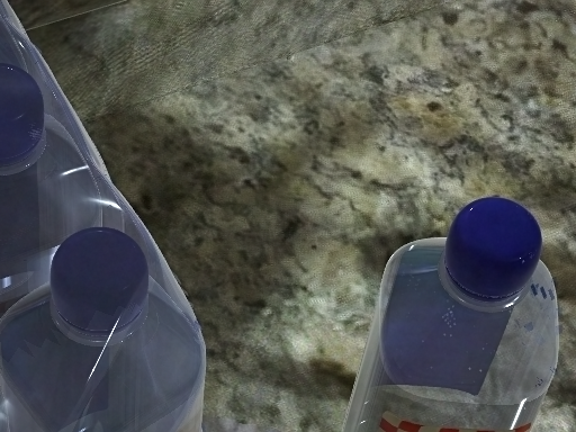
From the viewpoint of this photo, point (203, 71) is 31.0 inches away.
In camera coordinates, point (322, 221) has a depth of 29.7 inches.
The depth of point (471, 32) is 32.7 inches.
Relative to the camera, point (60, 32) sits at a depth of 28.2 inches.
